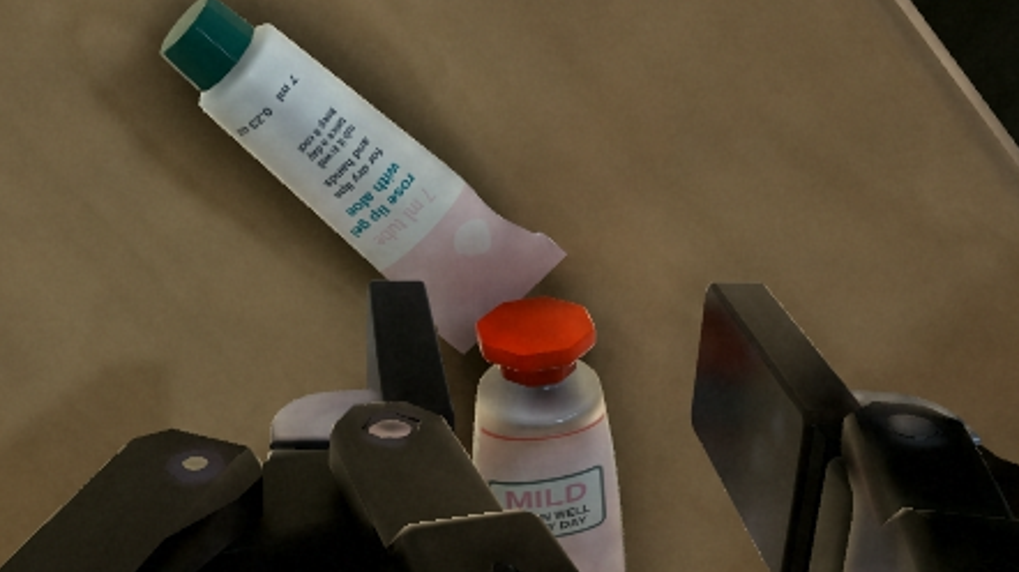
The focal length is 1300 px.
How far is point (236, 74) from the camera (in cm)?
17.7
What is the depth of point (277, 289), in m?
0.206
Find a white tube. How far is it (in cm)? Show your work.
Position in the image: (370, 164)
Endpoints: (336, 231), (412, 138)
Size in pixels = sqrt((412 - 336)**2 + (231 - 138)**2) = 120 px
Actual size ~ 1.8 cm
Depth = focal length * actual size / size in pixels = 1300 * 1.8 / 120 = 19.5 cm
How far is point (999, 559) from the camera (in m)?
0.097
